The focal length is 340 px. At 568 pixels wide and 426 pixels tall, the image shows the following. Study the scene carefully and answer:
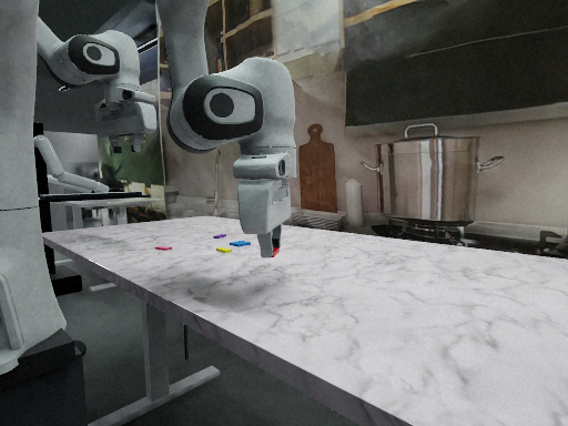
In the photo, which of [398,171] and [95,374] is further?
[95,374]

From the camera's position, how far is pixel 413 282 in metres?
0.586

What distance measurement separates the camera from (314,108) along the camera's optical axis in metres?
1.172

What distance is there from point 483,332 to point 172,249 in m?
0.728

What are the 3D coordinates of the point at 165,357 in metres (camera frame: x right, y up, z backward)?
(-0.490, -0.600, -1.415)

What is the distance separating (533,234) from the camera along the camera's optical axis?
0.825 metres

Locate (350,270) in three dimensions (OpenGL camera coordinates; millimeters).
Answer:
(129, -112, -669)

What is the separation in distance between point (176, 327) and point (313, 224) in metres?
1.361

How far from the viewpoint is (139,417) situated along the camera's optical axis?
133.7 centimetres

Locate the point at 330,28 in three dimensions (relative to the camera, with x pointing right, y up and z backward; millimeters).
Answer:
(146, 585, -1081)

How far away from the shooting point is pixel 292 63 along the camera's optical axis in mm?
1215

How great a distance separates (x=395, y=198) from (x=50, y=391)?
0.931 metres

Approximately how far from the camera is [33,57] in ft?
1.085

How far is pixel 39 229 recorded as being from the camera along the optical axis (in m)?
0.371

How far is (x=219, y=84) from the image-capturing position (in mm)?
447

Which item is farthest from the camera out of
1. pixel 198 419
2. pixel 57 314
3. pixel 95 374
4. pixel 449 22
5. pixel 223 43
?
pixel 95 374

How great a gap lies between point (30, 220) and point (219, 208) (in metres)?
1.303

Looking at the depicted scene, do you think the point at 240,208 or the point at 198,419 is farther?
the point at 198,419

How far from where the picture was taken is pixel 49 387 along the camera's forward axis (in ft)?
1.133

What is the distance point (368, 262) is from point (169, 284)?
1.325ft

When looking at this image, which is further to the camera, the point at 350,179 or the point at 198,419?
the point at 198,419

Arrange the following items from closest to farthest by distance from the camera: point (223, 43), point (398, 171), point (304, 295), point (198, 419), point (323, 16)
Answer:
point (304, 295) → point (398, 171) → point (323, 16) → point (198, 419) → point (223, 43)

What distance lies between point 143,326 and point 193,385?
1.220ft
